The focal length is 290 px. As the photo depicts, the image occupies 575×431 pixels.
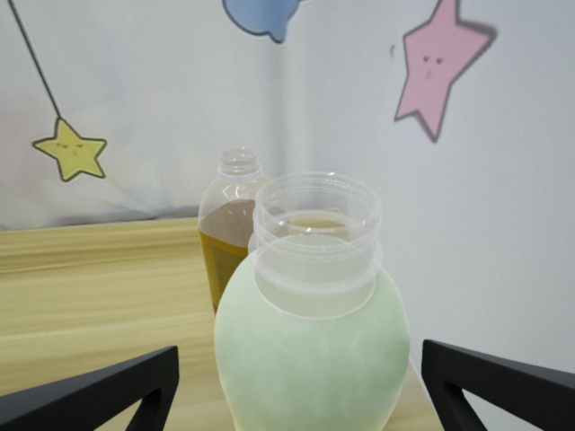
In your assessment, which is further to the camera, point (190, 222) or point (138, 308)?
point (190, 222)

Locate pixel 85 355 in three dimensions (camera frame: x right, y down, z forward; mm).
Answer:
(-176, 122, 255)

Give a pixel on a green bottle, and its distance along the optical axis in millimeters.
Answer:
(315, 288), 72 millimeters

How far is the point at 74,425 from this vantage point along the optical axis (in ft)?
0.185

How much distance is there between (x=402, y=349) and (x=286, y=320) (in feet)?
0.120

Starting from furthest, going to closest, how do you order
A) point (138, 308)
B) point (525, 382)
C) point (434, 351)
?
point (138, 308), point (434, 351), point (525, 382)

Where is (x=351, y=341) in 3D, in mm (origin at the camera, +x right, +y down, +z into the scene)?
(17, 33, 75)

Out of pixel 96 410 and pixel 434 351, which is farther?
pixel 434 351

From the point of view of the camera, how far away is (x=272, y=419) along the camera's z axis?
7.9cm

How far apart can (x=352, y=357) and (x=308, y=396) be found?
0.015 metres

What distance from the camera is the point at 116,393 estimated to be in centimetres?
6.9

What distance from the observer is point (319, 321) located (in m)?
0.076

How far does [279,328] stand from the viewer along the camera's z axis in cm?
7.7

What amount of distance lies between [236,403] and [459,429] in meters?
0.064

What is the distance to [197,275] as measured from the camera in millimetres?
339

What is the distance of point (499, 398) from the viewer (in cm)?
6.8

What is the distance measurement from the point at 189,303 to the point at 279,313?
25.4 centimetres

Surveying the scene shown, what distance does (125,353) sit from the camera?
10.08 inches
